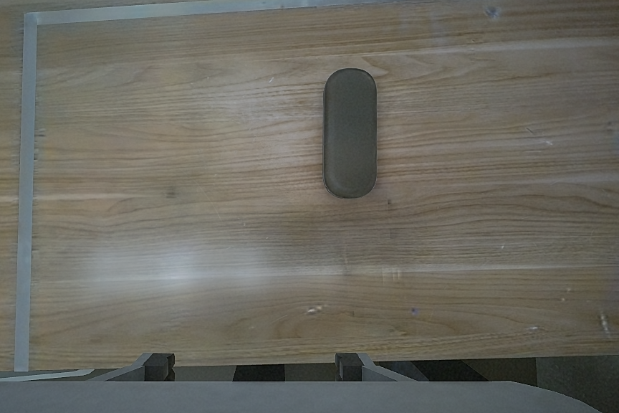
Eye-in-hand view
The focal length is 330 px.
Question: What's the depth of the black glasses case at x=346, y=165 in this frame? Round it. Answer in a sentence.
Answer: The picture puts the black glasses case at a depth of 0.39 meters.

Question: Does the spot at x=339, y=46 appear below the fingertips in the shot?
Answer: No.

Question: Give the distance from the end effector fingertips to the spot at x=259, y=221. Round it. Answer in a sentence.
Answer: Distance from the claw tips to the spot at x=259, y=221 is estimated at 0.27 meters.

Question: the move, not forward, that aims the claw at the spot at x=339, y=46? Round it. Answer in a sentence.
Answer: The alignment correction needed for the spot at x=339, y=46 in the gripper's own frame is 0.10 meters right and 0.30 meters up.

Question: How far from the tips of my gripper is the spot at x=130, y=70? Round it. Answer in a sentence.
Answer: From the end effector fingertips to the spot at x=130, y=70 it is 0.42 meters.

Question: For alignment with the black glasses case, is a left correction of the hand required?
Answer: No

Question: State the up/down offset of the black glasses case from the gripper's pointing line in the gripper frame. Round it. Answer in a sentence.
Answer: In the gripper's frame, the black glasses case sits relative to its pointing line, up or down, at 0.14 meters up.

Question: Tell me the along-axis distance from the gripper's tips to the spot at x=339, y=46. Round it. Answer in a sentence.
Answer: In the gripper's forward direction, the gap from the tips to the spot at x=339, y=46 measures 0.26 meters.

